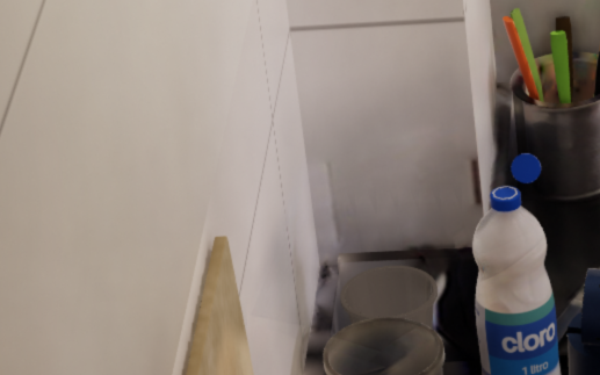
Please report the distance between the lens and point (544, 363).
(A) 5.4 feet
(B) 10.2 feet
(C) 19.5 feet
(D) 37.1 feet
B

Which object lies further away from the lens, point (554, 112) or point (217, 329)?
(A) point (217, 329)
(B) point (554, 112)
B

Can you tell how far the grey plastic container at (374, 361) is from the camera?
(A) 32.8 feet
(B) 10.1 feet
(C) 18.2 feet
B

